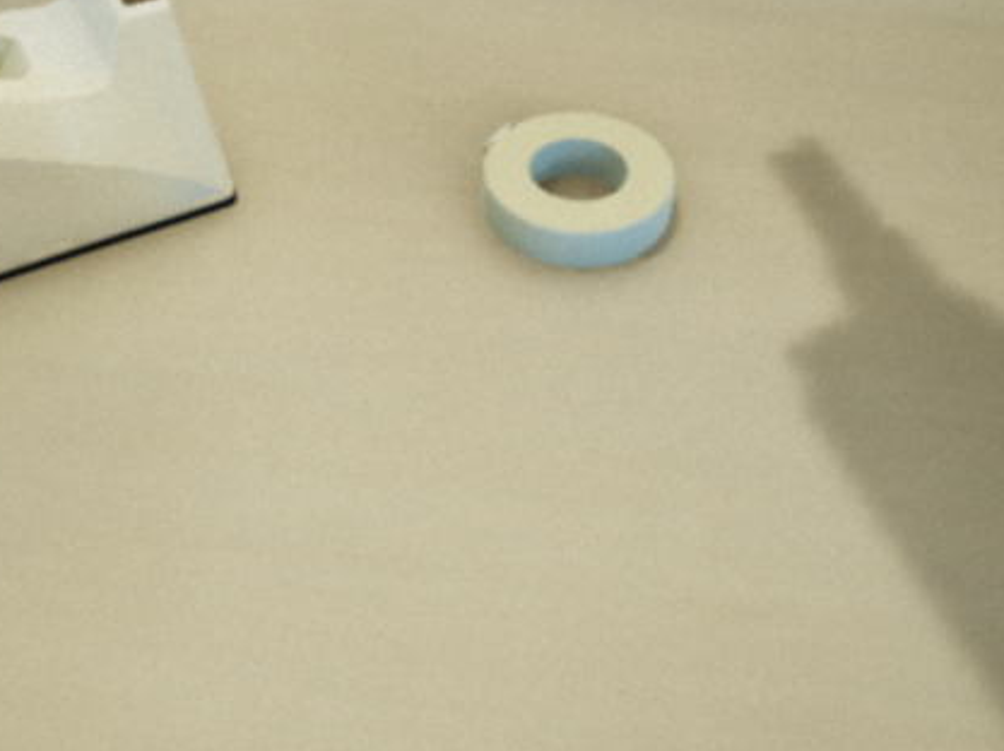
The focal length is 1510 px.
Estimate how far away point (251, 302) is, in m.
0.358
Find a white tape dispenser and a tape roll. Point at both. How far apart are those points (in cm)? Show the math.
White tape dispenser: at (104, 128), depth ≈ 35.5 cm
Tape roll: at (542, 150), depth ≈ 37.7 cm
Difference across the image ≈ 10.6 cm
Depth difference = 37.7 − 35.5 = 2.2 cm
Distance = √(difference across the image² + depth difference²) = √(10.6² + 2.2²) = 10.8 cm
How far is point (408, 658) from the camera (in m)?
0.286
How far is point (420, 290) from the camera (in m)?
0.359
